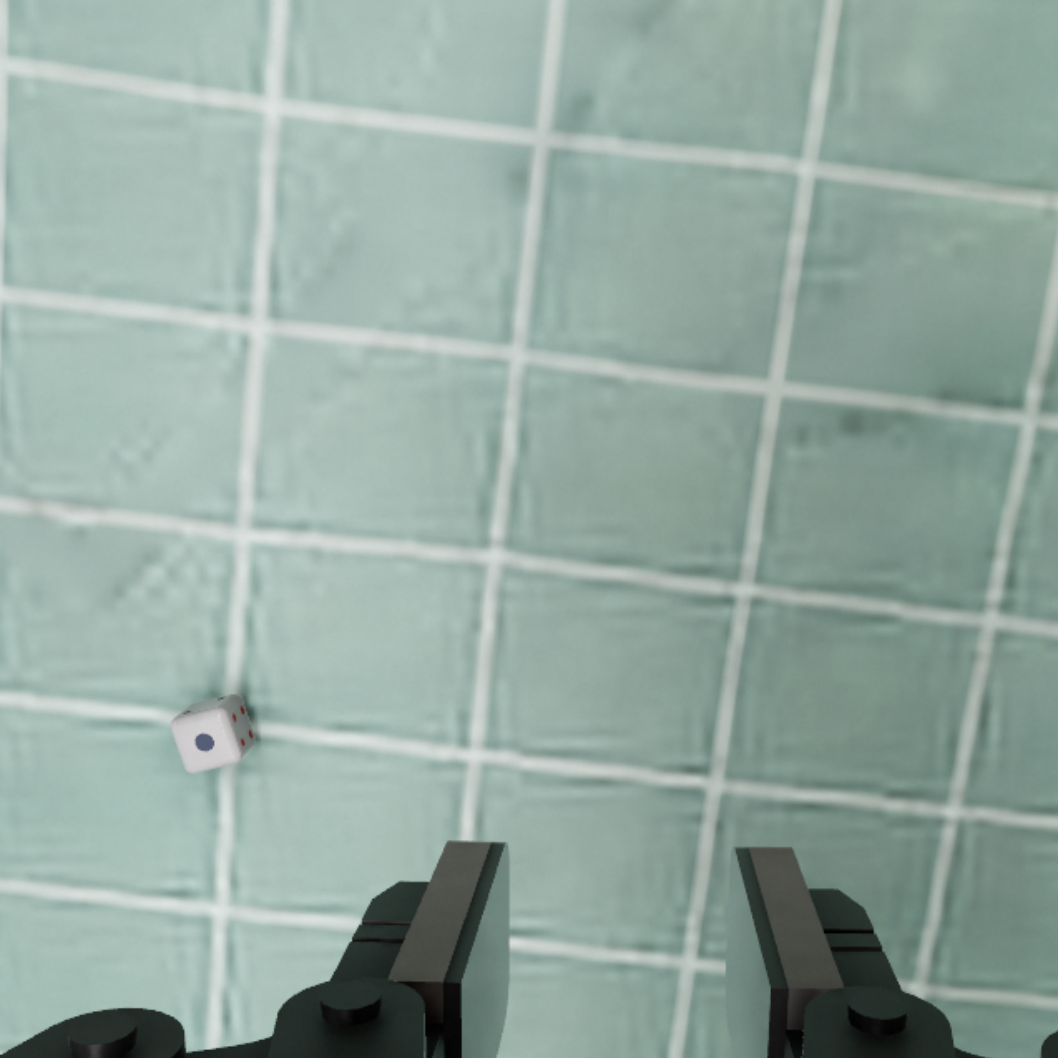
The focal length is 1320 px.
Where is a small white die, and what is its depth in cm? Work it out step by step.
Location: (213, 724)
Edges: (178, 745), (248, 722)
Size in the image = √((248 - 178)² + (745 - 722)²) = 74 px
True size ≈ 1.4 cm
Depth = focal length × true size / size in the image = 1320 × 1.4 / 74 = 25.0 cm
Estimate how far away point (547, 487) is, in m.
0.247
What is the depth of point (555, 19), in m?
0.228
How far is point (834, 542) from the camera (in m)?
0.249
